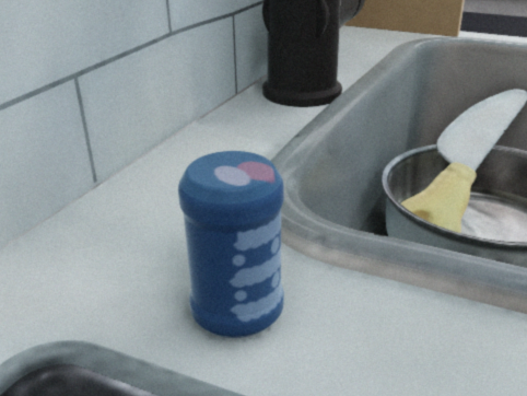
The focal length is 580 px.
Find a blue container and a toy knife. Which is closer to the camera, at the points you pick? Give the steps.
Blue container: pixel (238, 261), depth ~ 11.7 cm
Toy knife: pixel (470, 146), depth ~ 29.9 cm
Depths: 11.7 < 29.9
Answer: blue container
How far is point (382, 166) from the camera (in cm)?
29.9
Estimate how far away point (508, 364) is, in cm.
12.2
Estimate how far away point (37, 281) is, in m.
0.14
